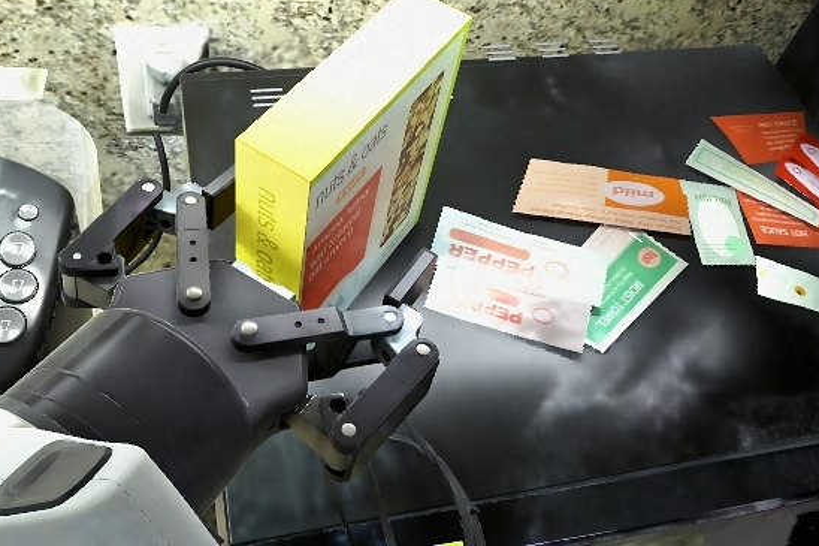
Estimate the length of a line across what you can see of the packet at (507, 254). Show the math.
Real size ≈ 10.6 cm
Edge pixels: (435, 233), (603, 283)
Apparent size = √((603 - 435)² + (283 - 233)²) = 175 px
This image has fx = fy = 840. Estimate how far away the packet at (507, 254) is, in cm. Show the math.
Depth = focal length × real size / apparent size = 840 × 10.6 / 175 = 50.9 cm
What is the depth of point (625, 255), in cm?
52.8
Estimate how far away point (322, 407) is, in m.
0.29
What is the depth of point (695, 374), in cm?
48.1
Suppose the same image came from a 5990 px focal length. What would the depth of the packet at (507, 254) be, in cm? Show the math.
Depth = focal length × real size / apparent size = 5990 × 10.6 / 175 = 362.8 cm
